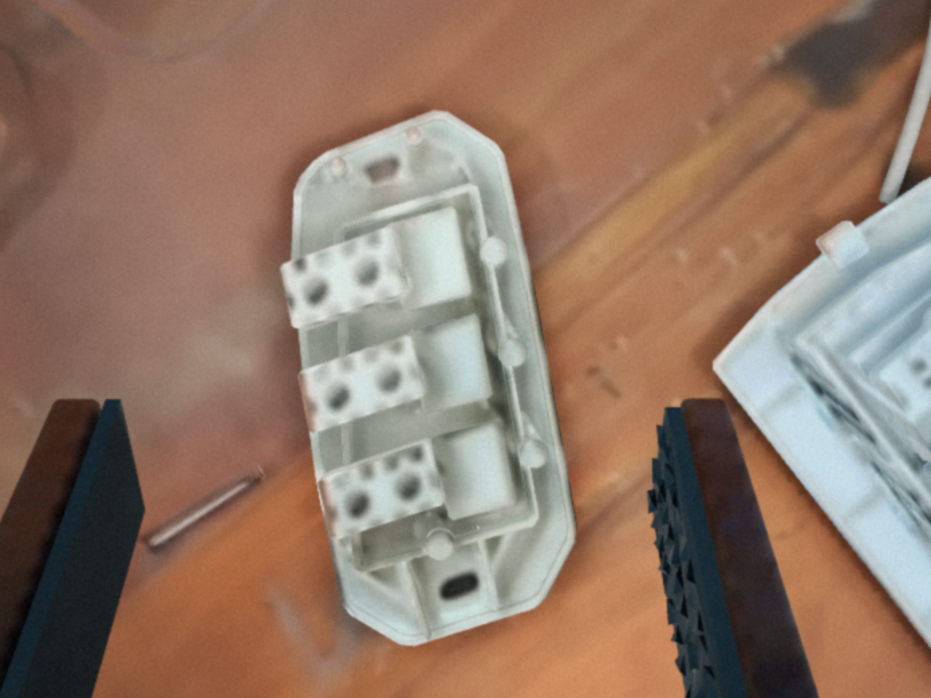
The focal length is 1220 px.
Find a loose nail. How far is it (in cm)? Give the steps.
Location: (219, 499)
Edges: (162, 543), (260, 470)
Span in the image = √((260 − 162)² + (543 − 470)²) = 122 px
Physical span ≈ 2.7 cm
Depth = focal length × physical span / span in the image = 1220 × 2.7 / 122 = 27.0 cm
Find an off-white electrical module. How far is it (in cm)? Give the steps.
Location: (413, 553)
Edges: (380, 130), (469, 628)
Span in the image = √((469 − 380)² + (628 − 130)²) = 506 px
Physical span ≈ 10.2 cm
Depth = focal length × physical span / span in the image = 1220 × 10.2 / 506 = 24.6 cm
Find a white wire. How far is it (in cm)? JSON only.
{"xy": [896, 166], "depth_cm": 25.1}
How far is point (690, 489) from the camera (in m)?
0.146
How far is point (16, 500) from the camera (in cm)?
14.3
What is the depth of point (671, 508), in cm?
14.9
